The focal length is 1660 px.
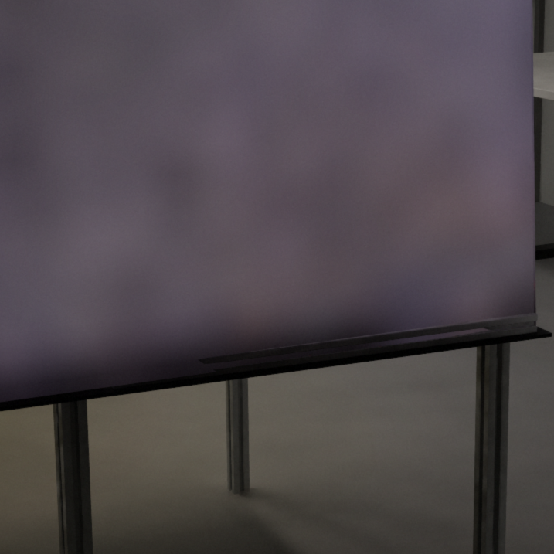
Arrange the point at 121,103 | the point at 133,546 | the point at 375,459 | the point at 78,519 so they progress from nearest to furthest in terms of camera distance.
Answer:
the point at 121,103
the point at 78,519
the point at 133,546
the point at 375,459

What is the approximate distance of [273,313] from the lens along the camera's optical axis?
244.5cm

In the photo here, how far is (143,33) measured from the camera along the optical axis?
227.3 cm

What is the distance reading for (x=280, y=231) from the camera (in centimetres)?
242.6

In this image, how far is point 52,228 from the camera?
7.448 feet

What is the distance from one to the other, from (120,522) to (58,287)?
1446mm

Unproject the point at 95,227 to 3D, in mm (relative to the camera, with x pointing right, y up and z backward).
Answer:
(-252, 69, -2297)

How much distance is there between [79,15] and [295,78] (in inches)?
13.49

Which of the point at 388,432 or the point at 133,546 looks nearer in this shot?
the point at 133,546

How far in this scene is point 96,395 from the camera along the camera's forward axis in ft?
7.684

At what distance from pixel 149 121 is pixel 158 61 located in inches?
3.32

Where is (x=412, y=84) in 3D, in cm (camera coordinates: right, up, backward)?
(20.3, 28.8, -248.0)

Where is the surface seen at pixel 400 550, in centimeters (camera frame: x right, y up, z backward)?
(25.9, -57.4, -347.4)

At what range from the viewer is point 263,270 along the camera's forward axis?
242.5 cm

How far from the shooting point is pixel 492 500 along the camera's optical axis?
2718 millimetres

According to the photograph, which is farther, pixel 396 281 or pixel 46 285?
pixel 396 281

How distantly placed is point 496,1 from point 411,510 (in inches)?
58.94

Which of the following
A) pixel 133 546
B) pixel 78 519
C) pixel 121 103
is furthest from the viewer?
pixel 133 546

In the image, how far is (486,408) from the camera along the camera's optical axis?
2.680 metres

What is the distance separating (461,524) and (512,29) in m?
1.406

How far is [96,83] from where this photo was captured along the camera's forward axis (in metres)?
2.256

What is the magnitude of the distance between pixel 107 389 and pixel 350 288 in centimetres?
40.3

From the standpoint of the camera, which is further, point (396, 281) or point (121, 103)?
point (396, 281)
